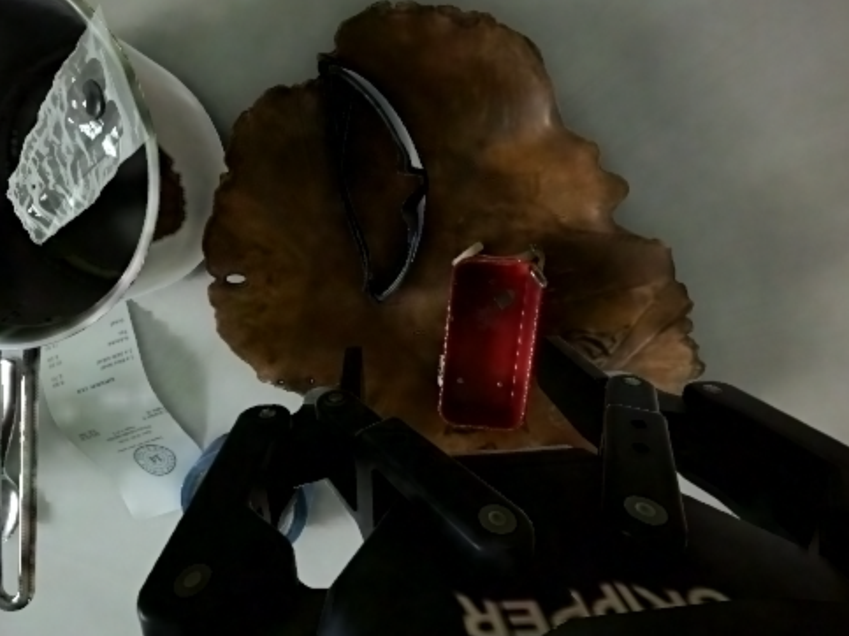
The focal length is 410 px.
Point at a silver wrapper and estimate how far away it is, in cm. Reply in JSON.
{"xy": [111, 130], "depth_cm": 16.4}
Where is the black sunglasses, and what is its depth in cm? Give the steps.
Position in the image: (406, 144)
Opposite edges: (364, 75), (401, 282)
Size in the image = sqrt((401 - 364)^2 + (282 - 75)^2) = 210 px
Actual size ≈ 11.2 cm
Distance from the camera = focal length * actual size / size in the image = 410 * 11.2 / 210 = 21.9 cm
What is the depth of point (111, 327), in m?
0.295
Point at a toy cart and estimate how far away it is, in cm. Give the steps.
Position in the image: (487, 376)
Opposite edges: (478, 428), (501, 256)
Size in the image = sqrt((501 - 478)^2 + (428 - 256)^2) = 174 px
Actual size ≈ 10.1 cm
Distance from the camera = focal length * actual size / size in the image = 410 * 10.1 / 174 = 23.8 cm
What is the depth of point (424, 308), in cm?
27.7
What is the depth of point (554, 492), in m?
0.081
